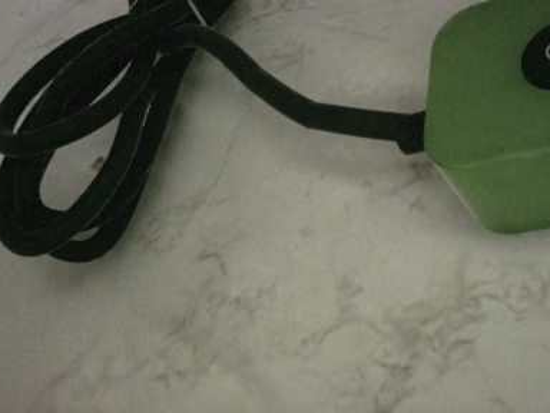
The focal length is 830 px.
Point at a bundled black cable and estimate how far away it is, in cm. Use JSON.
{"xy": [58, 124], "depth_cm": 23.9}
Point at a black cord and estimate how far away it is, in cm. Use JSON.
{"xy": [234, 60], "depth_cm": 23.4}
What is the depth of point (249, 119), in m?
0.263
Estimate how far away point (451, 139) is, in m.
0.174
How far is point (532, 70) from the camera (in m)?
0.169
